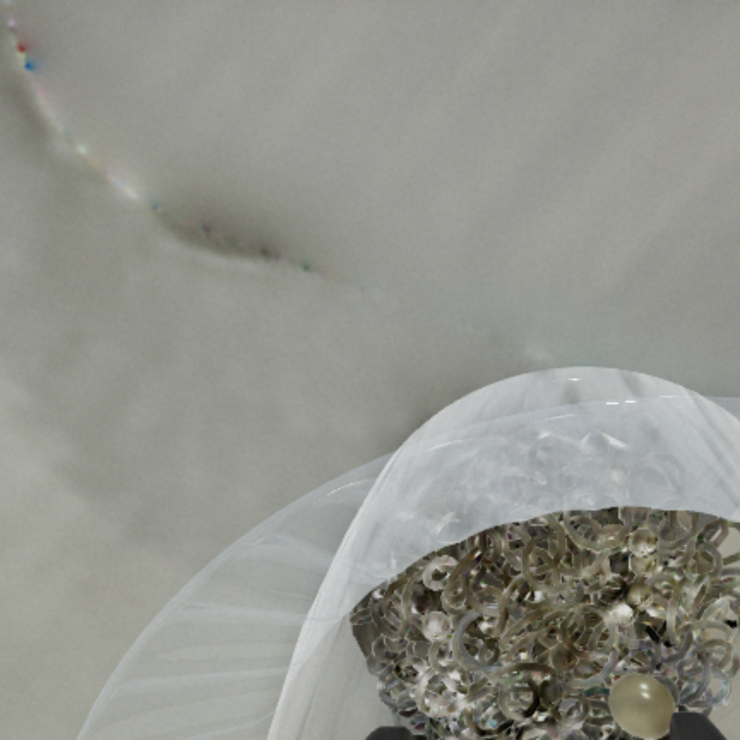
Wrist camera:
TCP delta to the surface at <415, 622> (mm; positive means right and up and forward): (-14, 2, 20)
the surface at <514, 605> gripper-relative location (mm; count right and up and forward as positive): (-3, 5, 19)
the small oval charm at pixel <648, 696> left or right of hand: right
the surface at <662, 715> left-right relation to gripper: right
